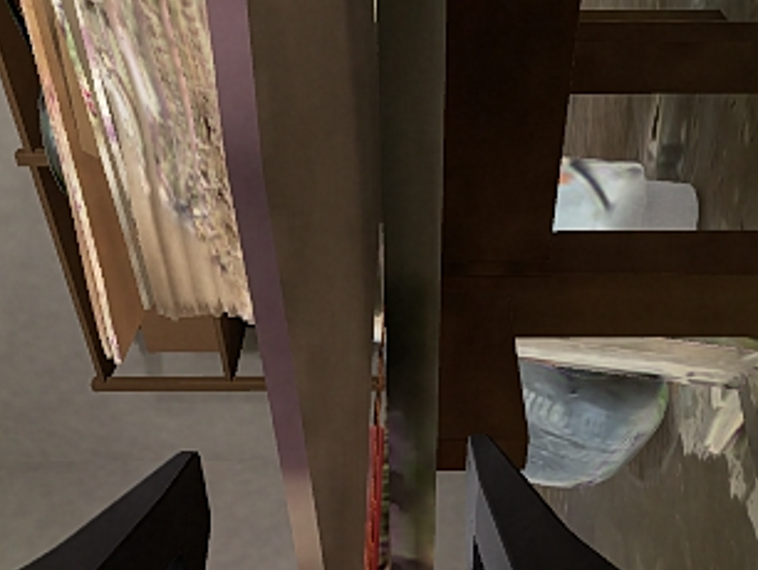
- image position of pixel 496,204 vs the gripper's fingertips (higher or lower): higher
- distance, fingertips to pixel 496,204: 11.8 inches
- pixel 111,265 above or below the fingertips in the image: above
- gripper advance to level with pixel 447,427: 7.3 inches
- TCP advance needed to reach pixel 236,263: 13.9 inches
